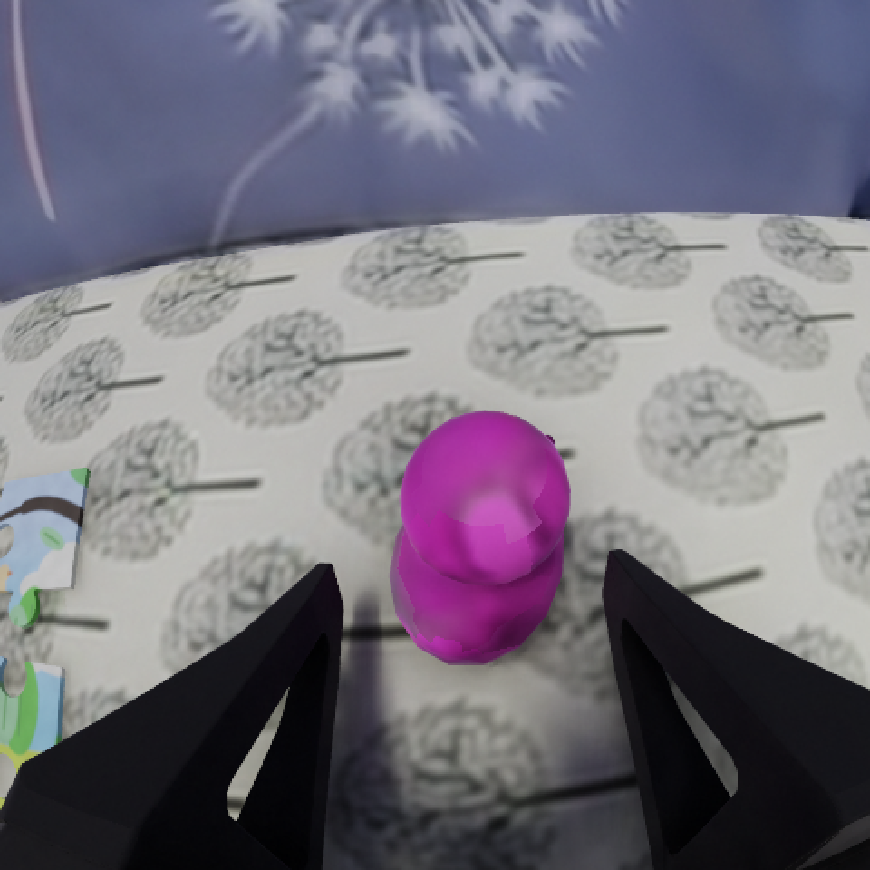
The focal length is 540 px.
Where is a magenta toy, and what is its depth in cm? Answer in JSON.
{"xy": [493, 573], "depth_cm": 9.8}
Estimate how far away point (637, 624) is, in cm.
8.5
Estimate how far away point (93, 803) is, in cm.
3.1
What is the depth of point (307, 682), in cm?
8.8
